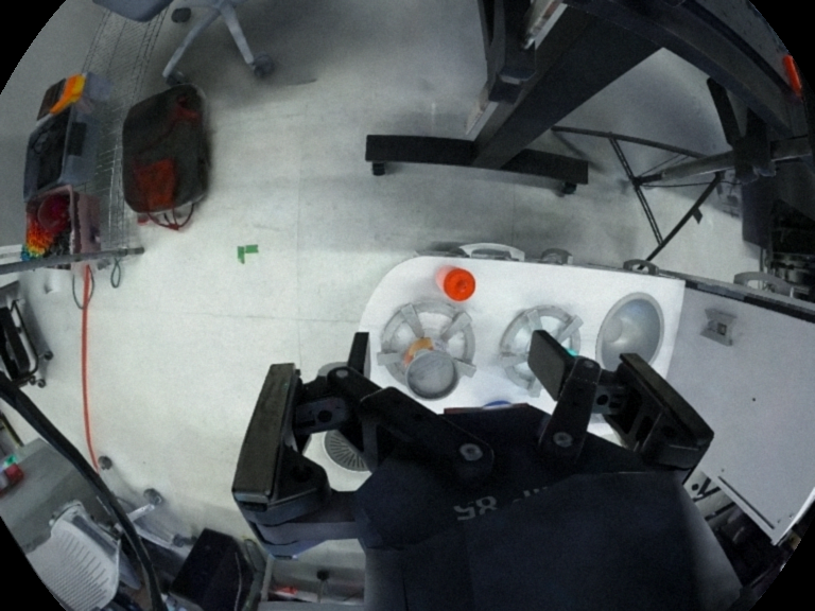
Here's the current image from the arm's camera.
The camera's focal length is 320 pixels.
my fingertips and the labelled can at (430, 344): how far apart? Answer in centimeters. about 21.3 cm
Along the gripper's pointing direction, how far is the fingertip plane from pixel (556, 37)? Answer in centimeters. about 13.7 cm
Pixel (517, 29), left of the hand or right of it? right
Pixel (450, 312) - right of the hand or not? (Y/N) Y
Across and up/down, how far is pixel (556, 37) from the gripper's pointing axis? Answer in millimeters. 138 mm to the right; 262 mm up
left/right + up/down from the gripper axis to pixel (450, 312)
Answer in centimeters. 4.4 cm to the right; 7.4 cm down
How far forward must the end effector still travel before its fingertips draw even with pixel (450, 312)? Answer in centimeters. about 23.3 cm
